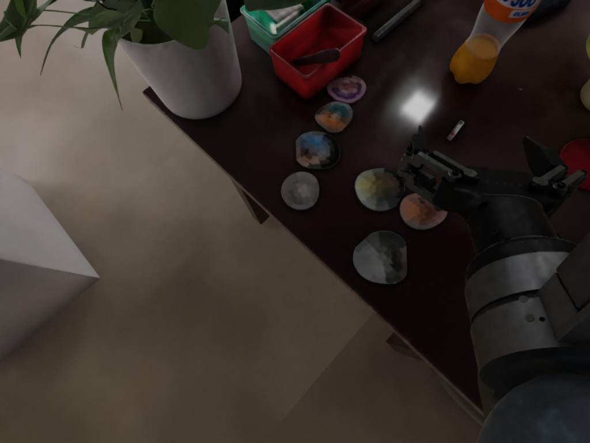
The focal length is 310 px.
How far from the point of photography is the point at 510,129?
50.3cm

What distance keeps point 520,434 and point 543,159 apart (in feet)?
0.821

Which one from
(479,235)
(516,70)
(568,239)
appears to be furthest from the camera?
(516,70)

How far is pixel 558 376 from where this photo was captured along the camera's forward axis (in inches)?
5.58

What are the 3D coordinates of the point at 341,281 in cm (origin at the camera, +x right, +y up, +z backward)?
(6.9, -9.0, -46.3)

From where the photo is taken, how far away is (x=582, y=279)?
13.1 centimetres

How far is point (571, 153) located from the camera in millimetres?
479

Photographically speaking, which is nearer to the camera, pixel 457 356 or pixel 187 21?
pixel 187 21

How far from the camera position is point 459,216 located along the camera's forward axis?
0.463 m

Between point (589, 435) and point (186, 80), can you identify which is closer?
point (589, 435)

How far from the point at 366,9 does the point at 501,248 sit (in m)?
0.578

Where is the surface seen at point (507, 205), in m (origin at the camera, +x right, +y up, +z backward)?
(0.148, 0.011, -0.215)

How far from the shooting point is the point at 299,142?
0.514 m

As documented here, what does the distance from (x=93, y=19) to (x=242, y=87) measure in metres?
0.251

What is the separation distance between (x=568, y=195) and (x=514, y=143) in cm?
27.2

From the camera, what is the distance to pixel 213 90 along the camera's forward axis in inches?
19.13

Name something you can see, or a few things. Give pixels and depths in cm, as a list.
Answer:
- grey round coaster (389, 260): 44.6 cm
- clear bottle (472, 52): 47.7 cm
- purple round coaster (357, 89): 53.9 cm
- blue round coaster (307, 148): 50.9 cm
- potted plant (198, 82): 45.8 cm

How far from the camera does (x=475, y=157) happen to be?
491mm
